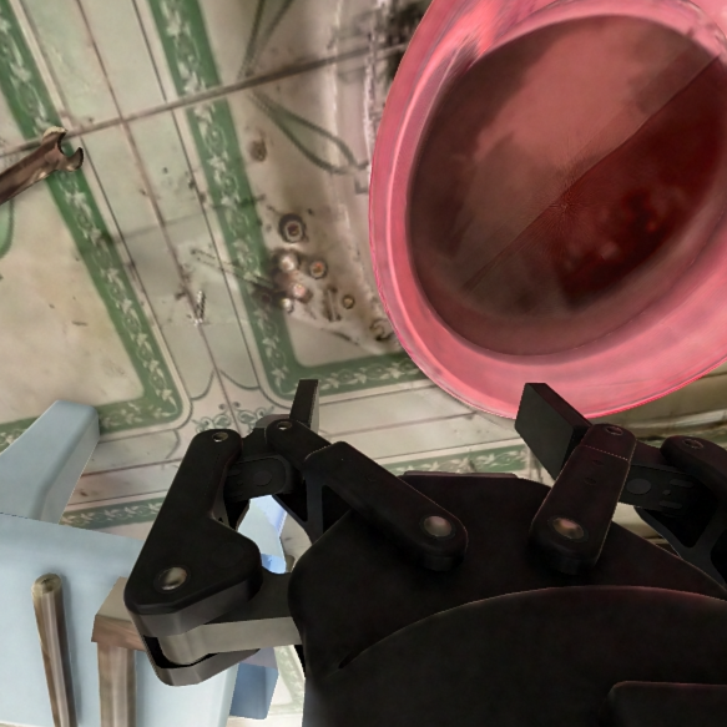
Operator: How far is the wrench at (1, 190) from where the fingertips are?
Robot: roughly 0.357 metres
Operator: How far ahead along the tool axis is the spot at pixel (400, 141) from the TCP?
Robot: roughly 0.092 metres
Operator: Measure how far the spot at pixel (400, 141) sits above or below the gripper's centerline in the wrist view.
Robot: up 0.106 metres
